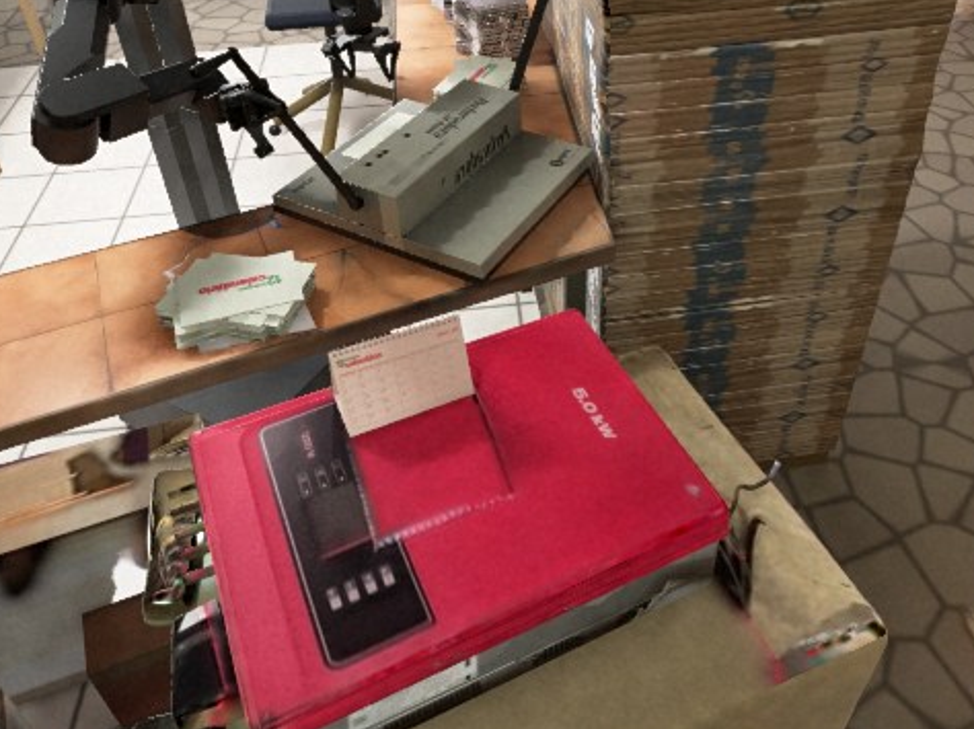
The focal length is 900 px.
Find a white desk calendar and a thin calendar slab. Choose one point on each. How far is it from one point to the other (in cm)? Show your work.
White desk calendar: pixel (364, 376), depth ≈ 128.9 cm
Thin calendar slab: pixel (266, 284), depth ≈ 154.3 cm
Offset across the image ≈ 25.2 cm
Depth offset = 154.3 − 128.9 = 25.4 cm
Straight-line distance = √(offset across the image² + depth offset²) = √(25.2² + 25.4²) = 35.8 cm
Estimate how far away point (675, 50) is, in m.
1.615
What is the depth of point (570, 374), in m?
1.392
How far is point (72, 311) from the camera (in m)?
1.568
